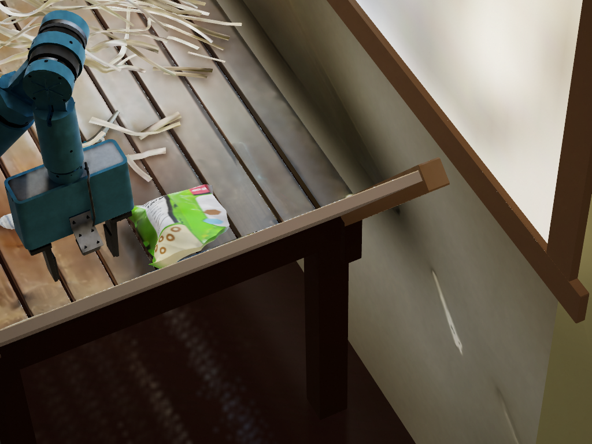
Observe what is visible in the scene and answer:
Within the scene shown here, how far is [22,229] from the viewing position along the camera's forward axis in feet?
6.653

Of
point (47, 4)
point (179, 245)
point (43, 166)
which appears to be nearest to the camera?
point (43, 166)

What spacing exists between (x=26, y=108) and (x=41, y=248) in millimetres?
179

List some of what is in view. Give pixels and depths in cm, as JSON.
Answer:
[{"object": "cream straw-like strips", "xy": [157, 10], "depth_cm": 266.7}, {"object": "green snack bag", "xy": [177, 221], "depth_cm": 229.7}]

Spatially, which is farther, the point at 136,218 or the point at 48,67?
the point at 136,218

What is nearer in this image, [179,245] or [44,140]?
[44,140]

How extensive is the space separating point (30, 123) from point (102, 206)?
0.431 feet

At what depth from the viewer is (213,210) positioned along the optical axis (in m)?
2.331

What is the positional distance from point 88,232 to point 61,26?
0.261 m

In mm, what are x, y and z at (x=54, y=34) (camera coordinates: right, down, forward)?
(-270, -209, 1924)

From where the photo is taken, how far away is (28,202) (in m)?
1.996

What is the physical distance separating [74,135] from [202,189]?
43.6cm

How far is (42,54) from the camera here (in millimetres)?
1911

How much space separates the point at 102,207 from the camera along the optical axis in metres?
2.061

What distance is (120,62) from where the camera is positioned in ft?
8.565

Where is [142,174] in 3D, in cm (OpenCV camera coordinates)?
(-21.9, -6.7, 245.7)

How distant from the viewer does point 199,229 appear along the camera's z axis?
2289 millimetres

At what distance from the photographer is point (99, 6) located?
8.432ft
